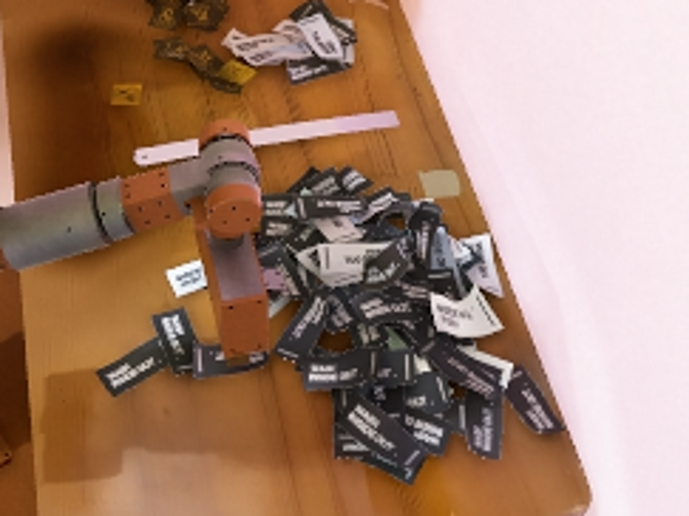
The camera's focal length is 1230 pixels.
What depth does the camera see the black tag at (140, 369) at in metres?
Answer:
1.31 m
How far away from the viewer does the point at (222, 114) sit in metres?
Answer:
1.55 m
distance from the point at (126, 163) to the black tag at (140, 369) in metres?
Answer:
0.30 m
